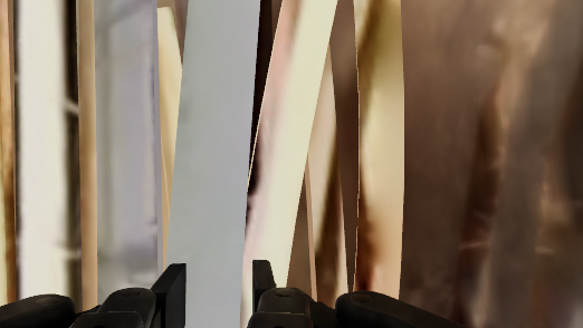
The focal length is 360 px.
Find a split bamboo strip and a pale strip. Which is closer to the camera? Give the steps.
Split bamboo strip: pixel (40, 48), depth ≈ 16.9 cm
Pale strip: pixel (211, 280), depth ≈ 13.4 cm
Comparison: 13.4 < 16.9
Closer: pale strip
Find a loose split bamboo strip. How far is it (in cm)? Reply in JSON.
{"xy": [379, 3], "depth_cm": 16.5}
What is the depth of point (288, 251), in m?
0.16
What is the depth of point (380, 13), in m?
0.17
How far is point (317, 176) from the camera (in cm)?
17.2
